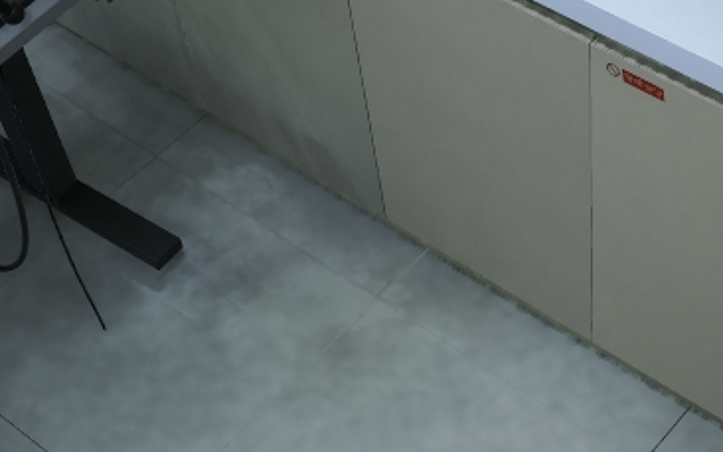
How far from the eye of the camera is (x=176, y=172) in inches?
120.39

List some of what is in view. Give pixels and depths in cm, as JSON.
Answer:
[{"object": "cabinet door", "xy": [455, 164], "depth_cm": 252.2}]

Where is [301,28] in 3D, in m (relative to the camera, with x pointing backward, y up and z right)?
(-2.585, 0.332, -0.101)

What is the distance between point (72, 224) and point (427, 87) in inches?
35.79

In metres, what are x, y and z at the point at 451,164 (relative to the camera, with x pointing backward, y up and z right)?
(-2.531, 0.102, 0.150)

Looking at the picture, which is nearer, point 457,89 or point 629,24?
point 629,24

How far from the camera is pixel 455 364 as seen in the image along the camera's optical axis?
2677 millimetres

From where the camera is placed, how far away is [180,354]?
9.075 ft

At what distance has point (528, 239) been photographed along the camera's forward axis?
8.252 ft

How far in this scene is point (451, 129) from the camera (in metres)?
2.46

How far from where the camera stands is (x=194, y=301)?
2842 millimetres

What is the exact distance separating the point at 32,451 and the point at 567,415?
36.73 inches

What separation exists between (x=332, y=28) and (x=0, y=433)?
0.93 meters

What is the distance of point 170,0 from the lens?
2856 mm

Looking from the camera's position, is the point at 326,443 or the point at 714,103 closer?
the point at 714,103

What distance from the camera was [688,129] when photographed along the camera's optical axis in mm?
2031

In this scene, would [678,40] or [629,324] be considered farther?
[629,324]

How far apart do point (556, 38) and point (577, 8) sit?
4.09 inches
